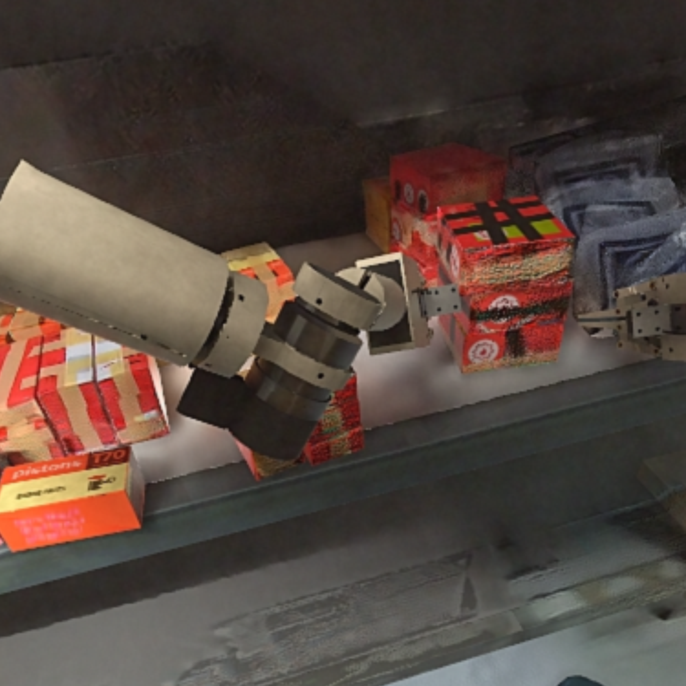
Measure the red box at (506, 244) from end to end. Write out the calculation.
Actual size ~ 15.6 cm
Edges: (437, 252), (575, 238)
Size in the image = sqrt((575 - 437)**2 + (252 - 238)**2) = 139 px
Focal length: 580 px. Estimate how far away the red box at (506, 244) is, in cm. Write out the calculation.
Depth = focal length * actual size / size in the image = 580 * 15.6 / 139 = 65.1 cm
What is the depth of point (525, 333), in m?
0.677
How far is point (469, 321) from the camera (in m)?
0.657
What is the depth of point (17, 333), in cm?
71.6
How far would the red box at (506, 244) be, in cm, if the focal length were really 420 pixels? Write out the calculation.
Depth = focal length * actual size / size in the image = 420 * 15.6 / 139 = 47.1 cm
